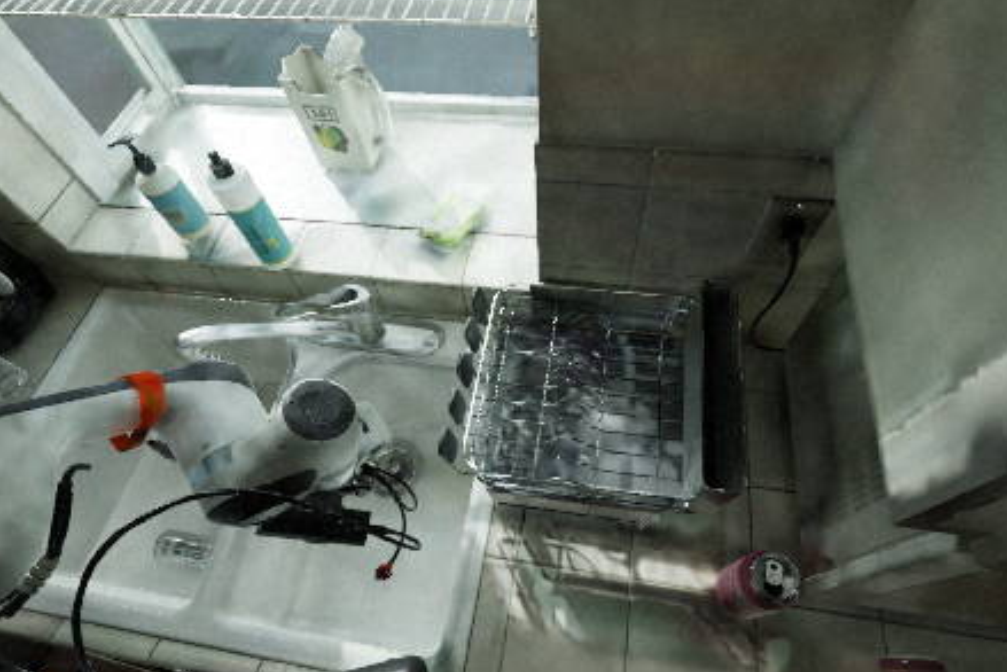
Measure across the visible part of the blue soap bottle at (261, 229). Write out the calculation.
Real span ≈ 16.8 cm
Opposite edges: (228, 179), (286, 266)
Apparent span = √((286 − 228)² + (266 − 179)²) = 105 px
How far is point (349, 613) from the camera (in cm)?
90.3
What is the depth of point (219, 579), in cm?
75.3
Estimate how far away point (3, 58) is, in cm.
82.2
